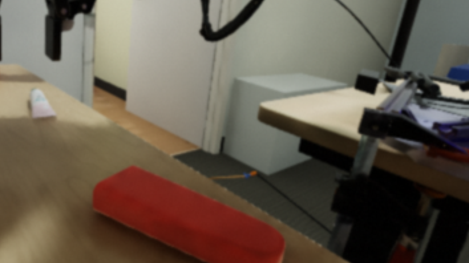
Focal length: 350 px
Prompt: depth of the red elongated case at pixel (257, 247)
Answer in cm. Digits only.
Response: 17.5

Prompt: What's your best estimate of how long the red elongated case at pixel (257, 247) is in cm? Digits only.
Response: 11.3

